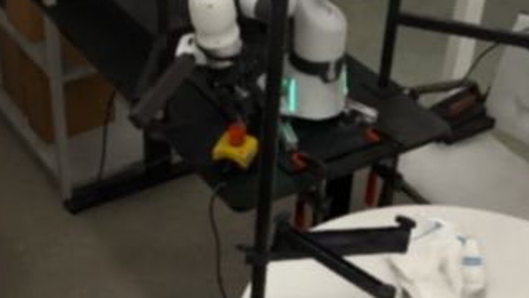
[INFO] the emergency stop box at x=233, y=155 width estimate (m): 0.09
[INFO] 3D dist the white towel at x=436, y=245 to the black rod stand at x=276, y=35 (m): 0.71
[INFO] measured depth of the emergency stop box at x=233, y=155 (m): 1.99
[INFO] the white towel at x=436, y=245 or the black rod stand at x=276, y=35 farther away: white towel
